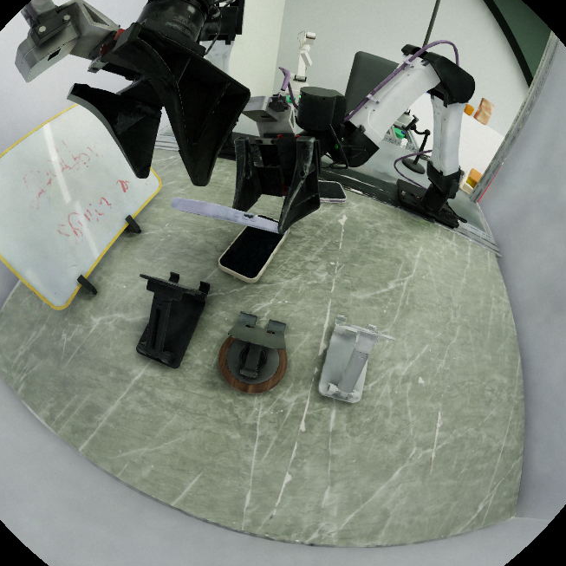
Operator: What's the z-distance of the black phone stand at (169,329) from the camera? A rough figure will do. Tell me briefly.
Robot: The black phone stand at (169,329) has a depth from the camera of 13 inches.
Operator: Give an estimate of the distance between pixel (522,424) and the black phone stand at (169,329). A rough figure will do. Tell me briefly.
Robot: Taking depth into account, pixel (522,424) and the black phone stand at (169,329) are 28 inches apart.
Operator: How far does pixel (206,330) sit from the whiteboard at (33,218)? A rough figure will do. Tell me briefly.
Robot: distance from the whiteboard at (33,218) to pixel (206,330) is roughly 14 inches
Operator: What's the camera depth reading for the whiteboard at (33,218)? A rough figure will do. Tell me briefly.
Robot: The estimated depth of the whiteboard at (33,218) from the camera is 10 inches.
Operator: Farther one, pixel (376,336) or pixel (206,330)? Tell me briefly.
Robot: From the camera's viewpoint, the farther of pixel (376,336) and pixel (206,330) is pixel (206,330).
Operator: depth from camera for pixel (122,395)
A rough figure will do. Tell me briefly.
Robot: The z-distance from the camera to pixel (122,395) is 11 inches.
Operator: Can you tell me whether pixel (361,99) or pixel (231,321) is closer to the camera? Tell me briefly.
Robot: Weighing pixel (361,99) against pixel (231,321) for camera distance, the nearer is pixel (231,321).
